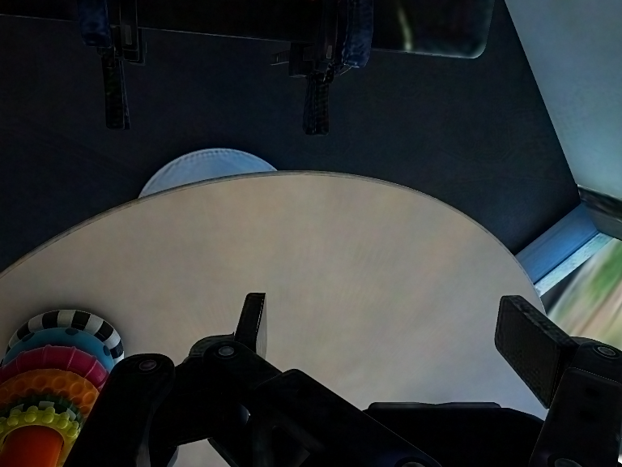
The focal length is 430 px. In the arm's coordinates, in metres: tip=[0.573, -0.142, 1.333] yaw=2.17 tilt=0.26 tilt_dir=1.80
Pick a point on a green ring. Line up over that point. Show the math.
Green ring: pixel (32, 397)
Going straight down, the gripper lands at: (205, 88)
Gap right in the image ≈ -0.203 m
Gap up in the image ≈ -0.164 m
Image right, in the arm's axes = (cos(yaw), sin(yaw)) = (cos(2.17), sin(2.17)) = (-0.564, 0.826)
Image up, in the arm's axes = (-sin(yaw), cos(yaw)) = (-0.826, -0.564)
Move = gap right × image right + gap up × image up = -0.203 × (-0.564, 0.826) + (-0.164) × (-0.826, -0.564) = (0.250, -0.075) m
Goal = tip + move = (0.573, -0.142) + (0.250, -0.075) = (0.823, -0.217) m
Length of the move = √(0.250² + (-0.075)²) = 0.261 m
Lined up to begin with (within 0.02 m)? 0.261 ≥ 0.02, so no
